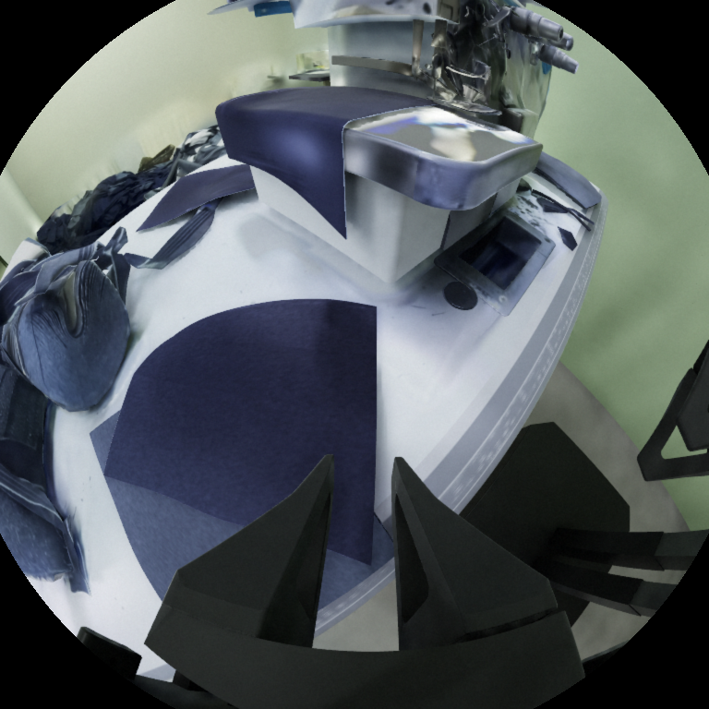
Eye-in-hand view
From the viewpoint of this photo, the spot at 462,629 is 1 inch away.
From the viewpoint of this photo, the striped blue fabric strip near 138,261 is 8 inches away.
From the viewpoint of this photo, the dark blue fabric panel near 314,157 is 4 inches away.
From the viewpoint of this photo, the spot at 516,495 is 21 inches away.
From the viewpoint of this photo, the spot at 125,525 is 4 inches away.
From the viewpoint of this photo, the dark navy fabric panel near 253,373 is 6 inches away.
In this image, the depth of the spot at 409,100 is roughly 4 inches.
From the viewpoint of this photo, the spot at 298,410 is 5 inches away.
